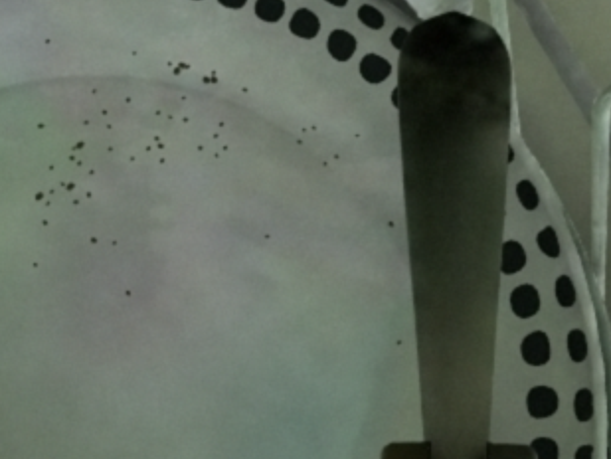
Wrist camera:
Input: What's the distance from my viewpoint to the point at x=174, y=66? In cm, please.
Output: 41.3 cm
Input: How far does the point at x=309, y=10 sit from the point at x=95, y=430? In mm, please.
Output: 116 mm
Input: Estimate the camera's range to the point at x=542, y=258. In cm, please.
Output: 37.2 cm
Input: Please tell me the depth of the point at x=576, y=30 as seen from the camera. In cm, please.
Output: 48.6 cm
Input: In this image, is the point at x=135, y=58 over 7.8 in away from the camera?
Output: yes
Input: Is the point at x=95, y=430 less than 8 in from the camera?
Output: no
